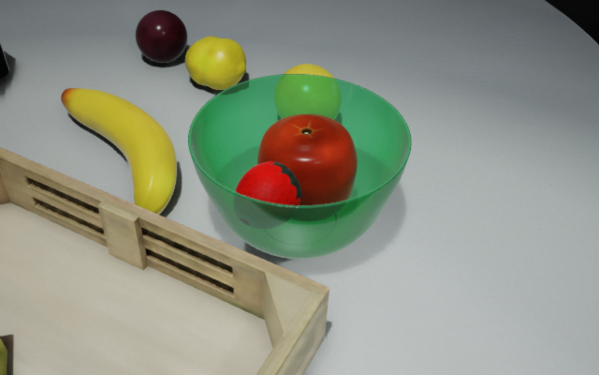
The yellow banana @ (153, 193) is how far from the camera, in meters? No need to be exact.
0.46 m

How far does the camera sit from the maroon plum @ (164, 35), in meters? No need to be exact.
0.61 m

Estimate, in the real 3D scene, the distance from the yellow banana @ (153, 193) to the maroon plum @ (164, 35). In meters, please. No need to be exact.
0.22 m

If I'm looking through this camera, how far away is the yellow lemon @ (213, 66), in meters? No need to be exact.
0.58 m

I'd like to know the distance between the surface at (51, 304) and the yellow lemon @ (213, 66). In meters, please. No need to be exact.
0.27 m

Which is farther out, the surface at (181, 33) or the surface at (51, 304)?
The surface at (181, 33)

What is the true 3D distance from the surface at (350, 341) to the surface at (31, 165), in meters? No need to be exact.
0.25 m

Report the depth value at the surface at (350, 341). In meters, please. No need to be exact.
0.40 m

